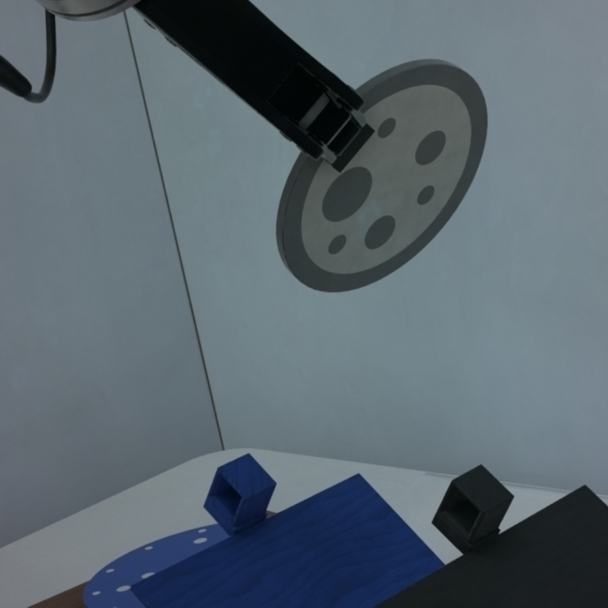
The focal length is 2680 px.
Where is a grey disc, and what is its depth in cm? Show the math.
Location: (313, 225)
Opposite edges: (295, 276), (471, 76)
Span in pixels = sqrt((471 - 295)^2 + (276 - 76)^2) = 266 px
True span: about 9.2 cm
Distance = focal length * true span / span in pixels = 2680 * 9.2 / 266 = 92.7 cm
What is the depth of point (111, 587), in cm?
95.6
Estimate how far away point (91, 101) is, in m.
1.379
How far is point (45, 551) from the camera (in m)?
1.327
